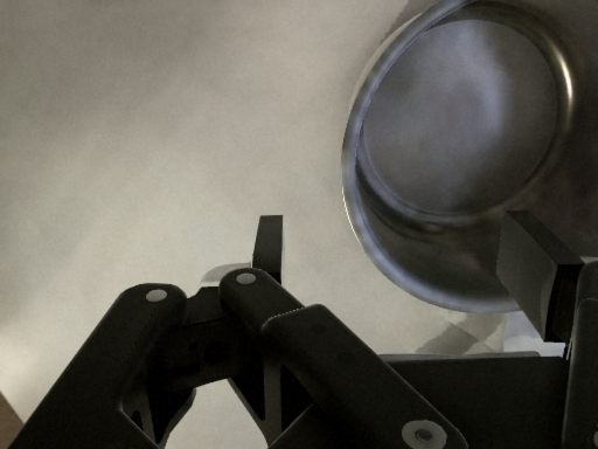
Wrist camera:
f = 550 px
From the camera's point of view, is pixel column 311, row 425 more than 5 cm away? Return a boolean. True
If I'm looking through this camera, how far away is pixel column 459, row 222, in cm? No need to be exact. 33
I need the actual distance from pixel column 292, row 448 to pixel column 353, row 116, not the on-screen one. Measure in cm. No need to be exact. 17
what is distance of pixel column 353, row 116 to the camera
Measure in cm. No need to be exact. 23
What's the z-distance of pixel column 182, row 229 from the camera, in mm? 334
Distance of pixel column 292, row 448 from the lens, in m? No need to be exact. 0.08
